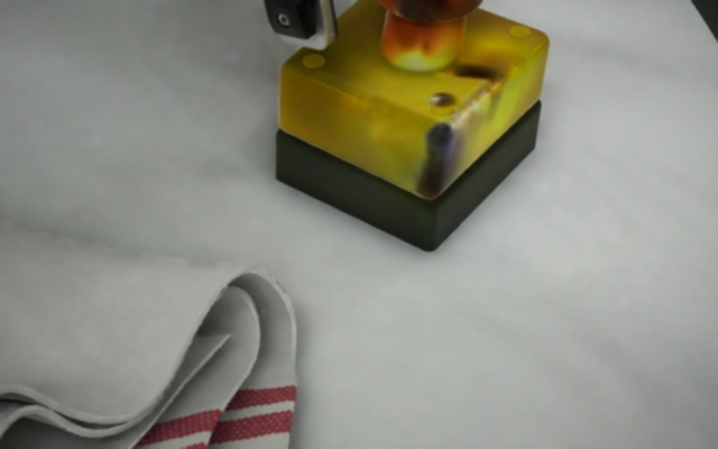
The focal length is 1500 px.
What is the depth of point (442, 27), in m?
0.514
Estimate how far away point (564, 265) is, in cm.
53.3
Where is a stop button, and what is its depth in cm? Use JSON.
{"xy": [461, 101], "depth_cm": 51.4}
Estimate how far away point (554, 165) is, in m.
0.572
